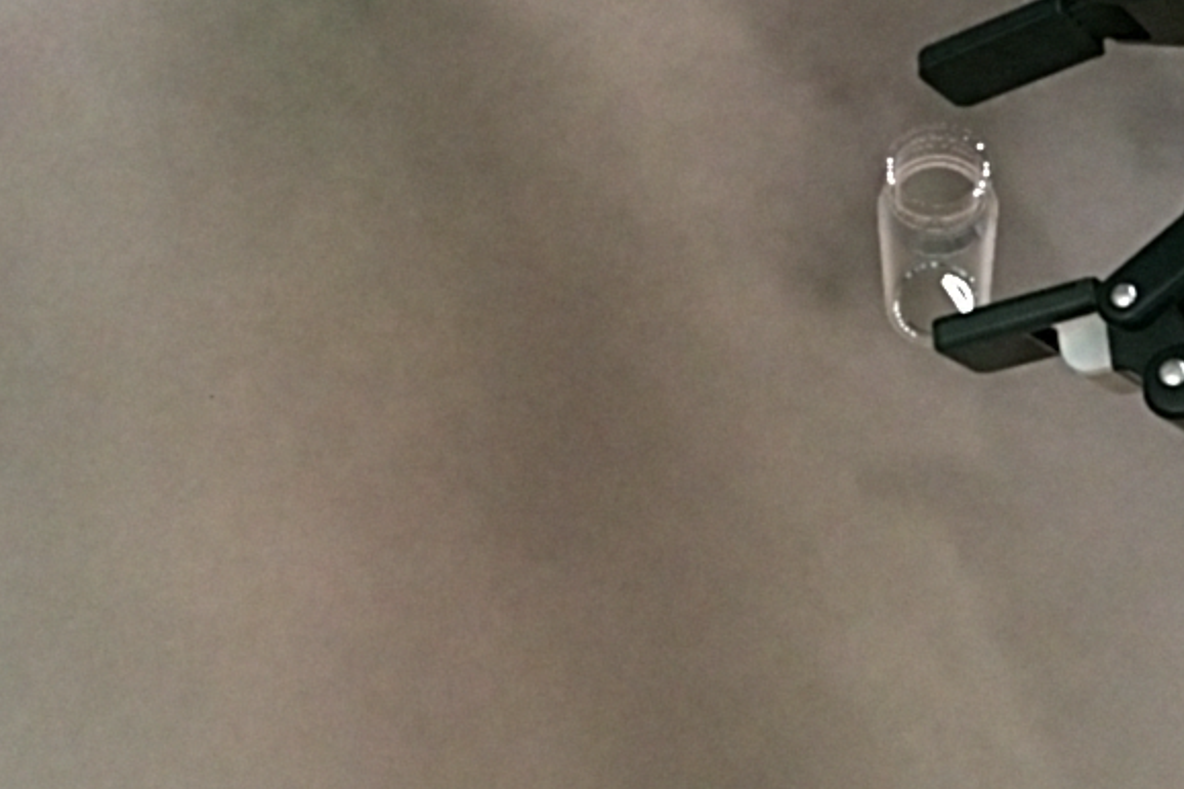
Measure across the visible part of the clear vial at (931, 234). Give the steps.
Real size ~ 2.6 cm
Edges: (880, 234), (995, 234)
Apparent size = 995 - 880 = 115 px
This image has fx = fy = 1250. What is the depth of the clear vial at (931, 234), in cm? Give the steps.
Depth = focal length * real size / apparent size = 1250 * 2.6 / 115 = 28.3 cm
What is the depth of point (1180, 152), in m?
0.342
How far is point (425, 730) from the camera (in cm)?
32.2
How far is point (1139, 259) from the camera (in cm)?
24.0
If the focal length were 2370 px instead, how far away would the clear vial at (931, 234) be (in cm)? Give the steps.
Depth = focal length * real size / apparent size = 2370 * 2.6 / 115 = 53.6 cm
